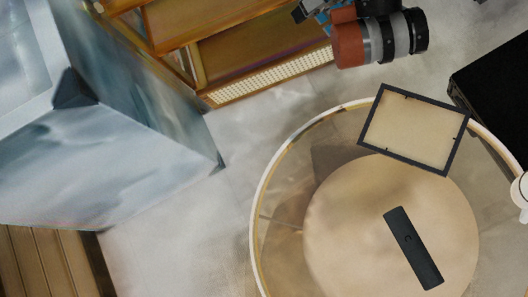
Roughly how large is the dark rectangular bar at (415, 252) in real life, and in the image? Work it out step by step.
True span ~ 17.8 cm
Opposite edges: (391, 209), (435, 287)
Apparent span = sqrt((435 - 391)**2 + (287 - 209)**2) = 90 px
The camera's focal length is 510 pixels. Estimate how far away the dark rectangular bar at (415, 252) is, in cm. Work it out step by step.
Depth = focal length * true span / apparent span = 510 * 17.8 / 90 = 100.9 cm
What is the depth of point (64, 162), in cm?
119.4
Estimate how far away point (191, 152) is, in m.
1.479
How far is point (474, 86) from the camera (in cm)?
121.7
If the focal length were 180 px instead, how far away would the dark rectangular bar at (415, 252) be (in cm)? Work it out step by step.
Depth = focal length * true span / apparent span = 180 * 17.8 / 90 = 35.6 cm
